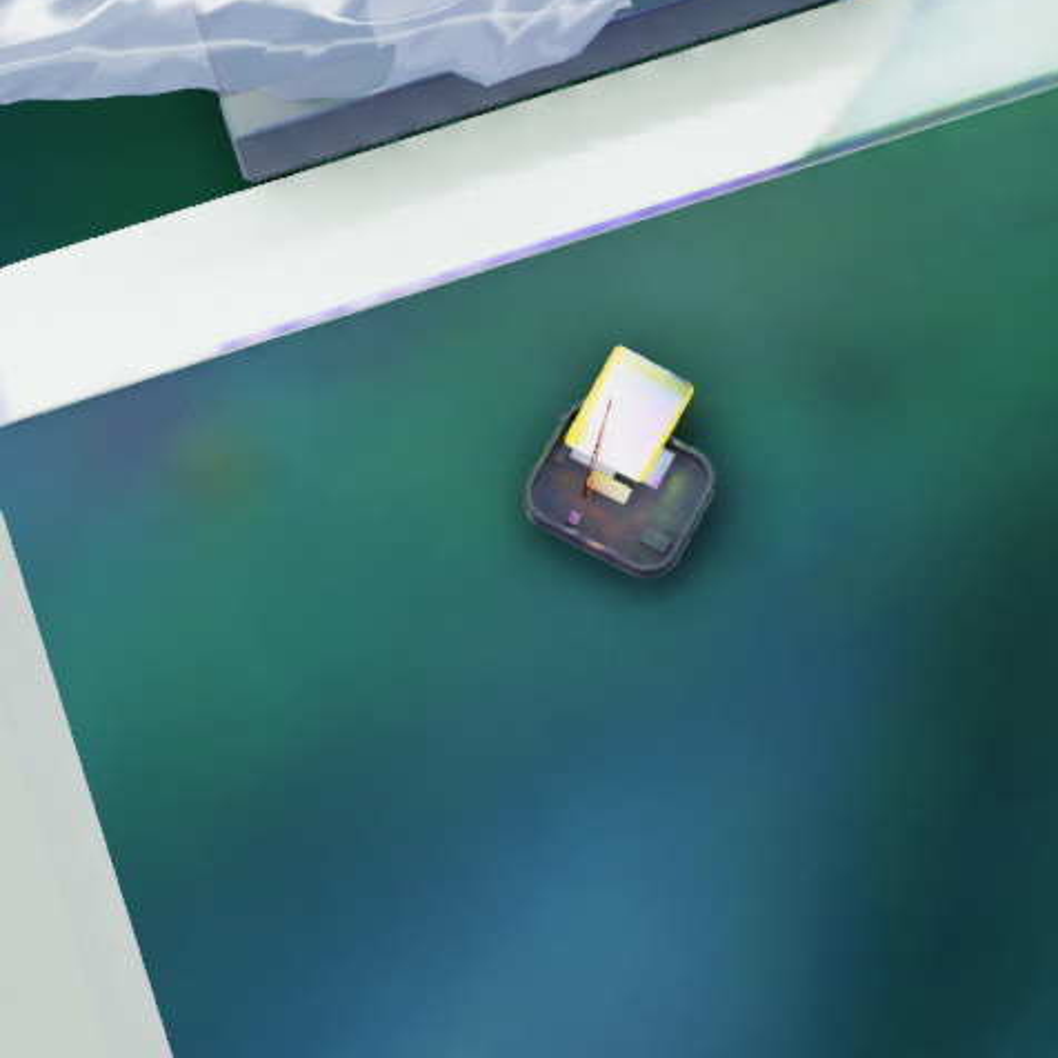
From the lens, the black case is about 4.2ft away.
